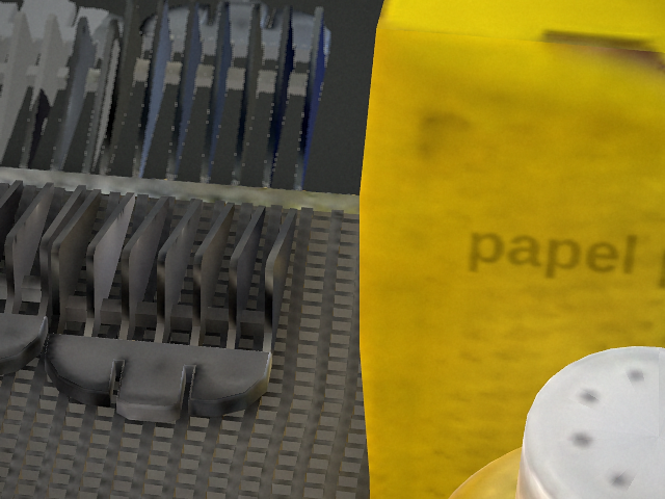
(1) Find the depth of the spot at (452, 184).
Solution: About 15.1 in
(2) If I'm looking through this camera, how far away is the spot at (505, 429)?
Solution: About 16.5 in
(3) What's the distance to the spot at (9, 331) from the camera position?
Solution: About 19.8 in
